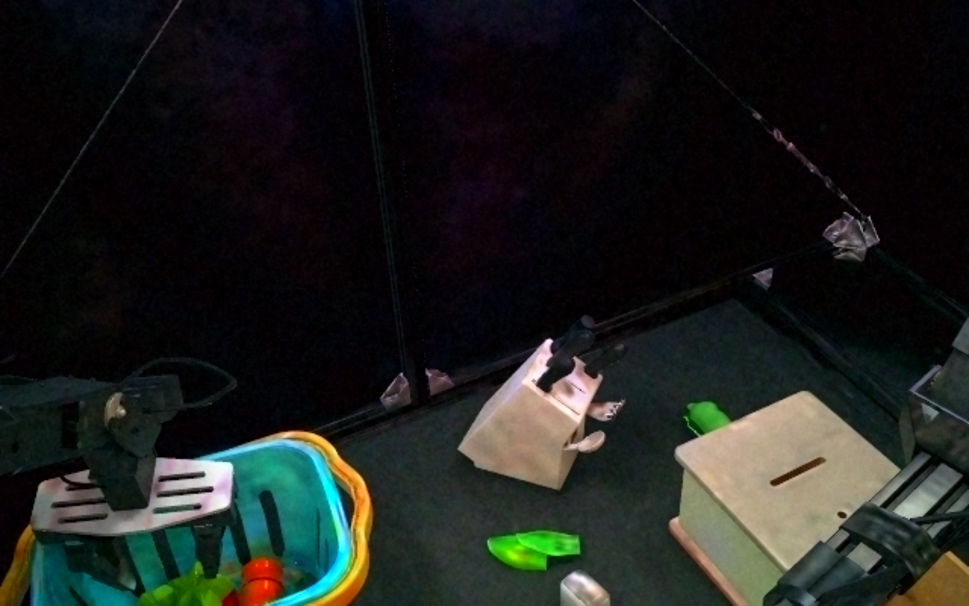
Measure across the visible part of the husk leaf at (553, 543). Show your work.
Actual size ≈ 5.5 cm
Opposite edges: (519, 543), (579, 543)
Apparent size = 579 - 519 = 60 px
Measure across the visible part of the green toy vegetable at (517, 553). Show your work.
Actual size ≈ 6.1 cm
Opposite edges: (489, 537), (546, 570)
Apparent size = √((546 - 489)² + (570 - 537)²) = 66 px
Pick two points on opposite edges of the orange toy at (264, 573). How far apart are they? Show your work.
Actual size ≈ 3.7 cm
Opposite edges: (241, 572), (282, 575)
Apparent size = √((282 - 241)² + (575 - 572)²) = 41 px
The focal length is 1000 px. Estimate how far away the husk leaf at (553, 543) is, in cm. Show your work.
Distance = focal length · actual size / apparent size = 1000 · 5.5 / 60 = 91.7 cm
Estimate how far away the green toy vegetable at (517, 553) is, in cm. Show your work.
Distance = focal length · actual size / apparent size = 1000 · 6.1 / 66 = 92.4 cm
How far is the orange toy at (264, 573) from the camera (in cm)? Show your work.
Distance = focal length · actual size / apparent size = 1000 · 3.7 / 41 = 90.2 cm
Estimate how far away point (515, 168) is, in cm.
97.5
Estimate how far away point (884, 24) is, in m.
1.094
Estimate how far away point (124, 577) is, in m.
0.827
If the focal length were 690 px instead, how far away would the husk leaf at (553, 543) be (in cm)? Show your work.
Distance = focal length · actual size / apparent size = 690 · 5.5 / 60 = 63.2 cm
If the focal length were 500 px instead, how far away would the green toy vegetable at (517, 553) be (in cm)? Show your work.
Distance = focal length · actual size / apparent size = 500 · 6.1 / 66 = 46.2 cm
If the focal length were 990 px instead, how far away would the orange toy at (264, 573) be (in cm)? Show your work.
Distance = focal length · actual size / apparent size = 990 · 3.7 / 41 = 89.3 cm
